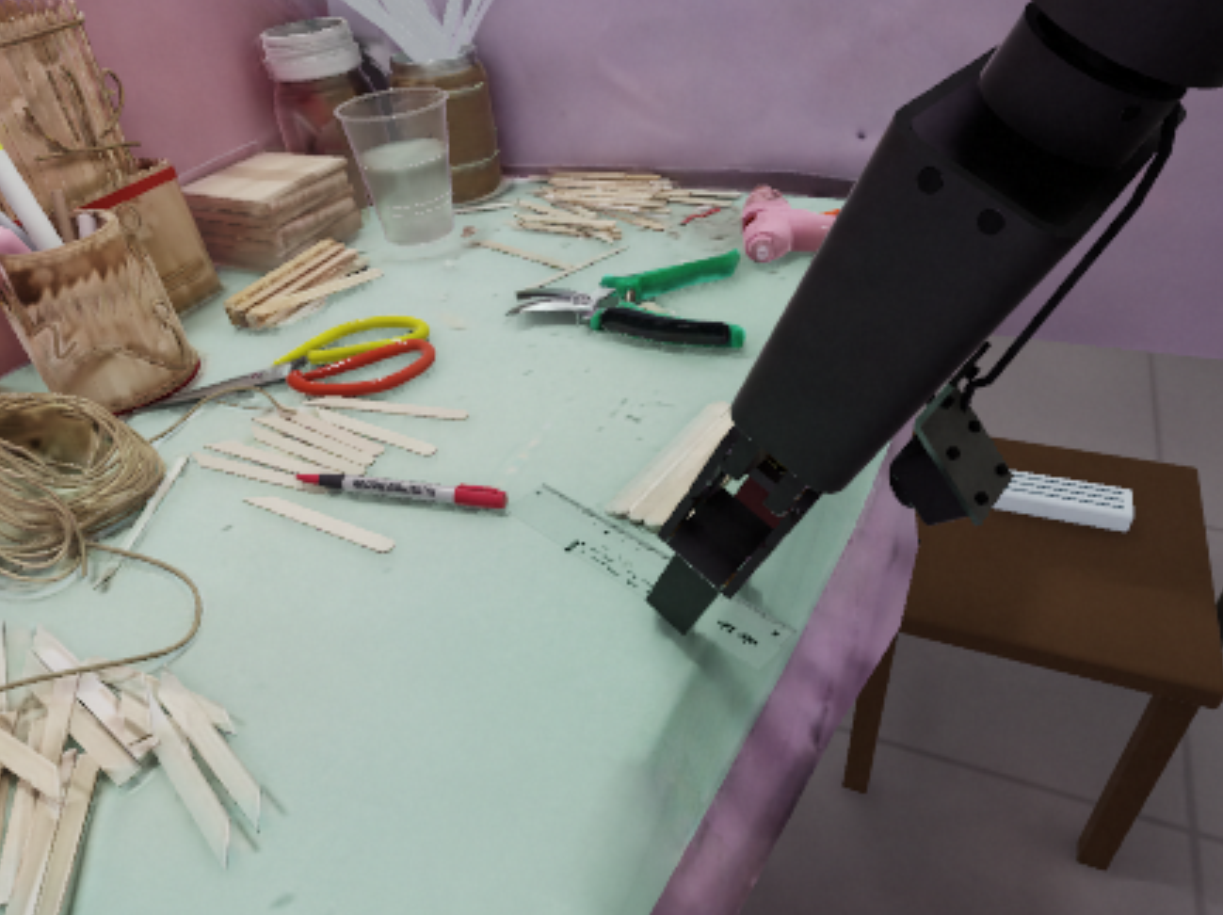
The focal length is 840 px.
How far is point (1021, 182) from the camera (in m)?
0.166
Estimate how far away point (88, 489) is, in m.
0.458
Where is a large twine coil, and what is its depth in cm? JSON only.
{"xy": [49, 489], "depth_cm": 43.3}
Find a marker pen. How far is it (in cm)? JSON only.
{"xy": [329, 481], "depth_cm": 46.1}
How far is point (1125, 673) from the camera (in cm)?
78.5
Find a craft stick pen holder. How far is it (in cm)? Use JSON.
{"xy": [120, 314], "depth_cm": 53.3}
